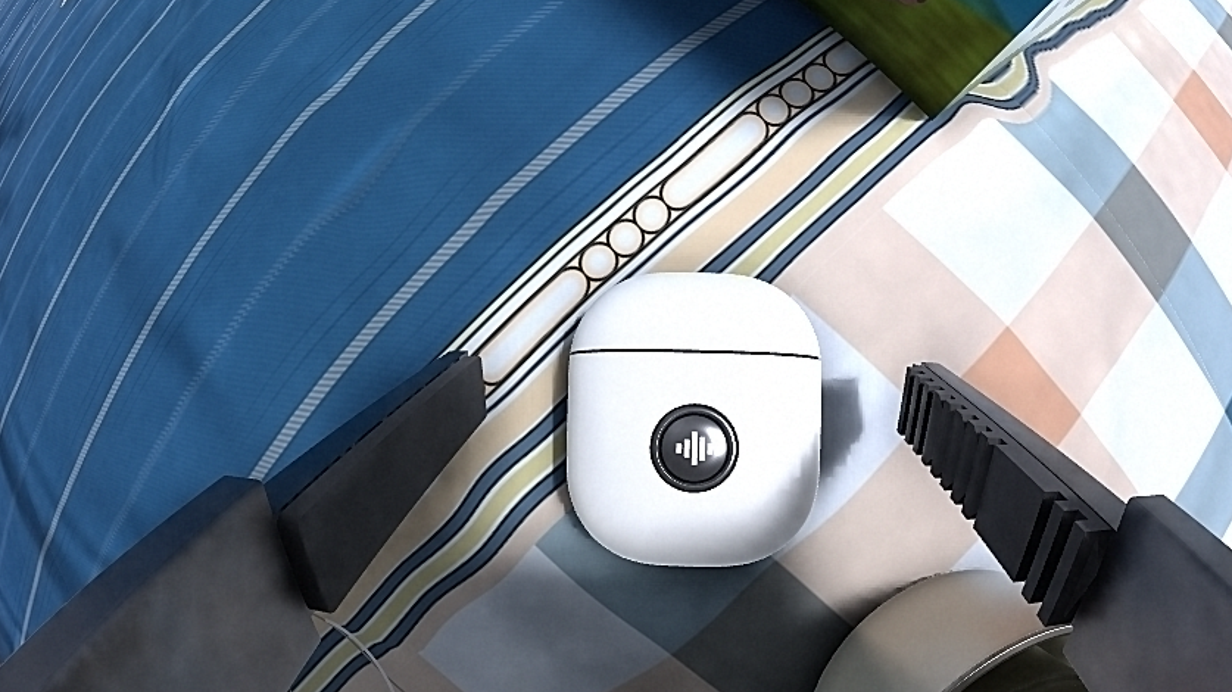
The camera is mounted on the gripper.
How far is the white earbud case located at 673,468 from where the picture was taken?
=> 0.095 meters
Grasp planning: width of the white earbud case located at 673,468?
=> 0.045 meters
